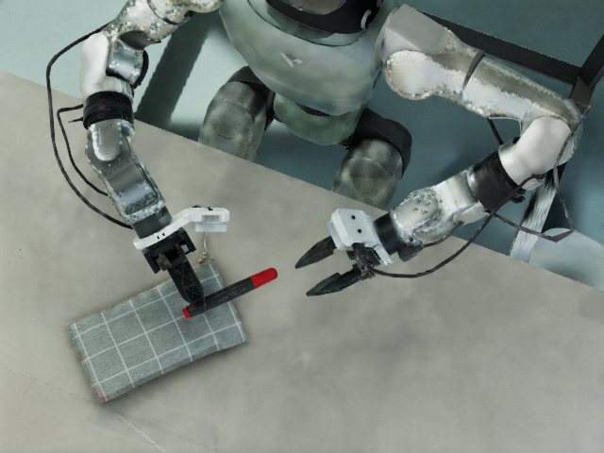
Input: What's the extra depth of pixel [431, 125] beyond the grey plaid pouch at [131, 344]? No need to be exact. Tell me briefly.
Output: Approximately 1.0 meters.
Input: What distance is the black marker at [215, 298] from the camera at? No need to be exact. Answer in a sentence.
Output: It's roughly 1.3 meters from the lens.
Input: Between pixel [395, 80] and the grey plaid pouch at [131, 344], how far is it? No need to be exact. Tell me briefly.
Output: Close to 0.5 meters.
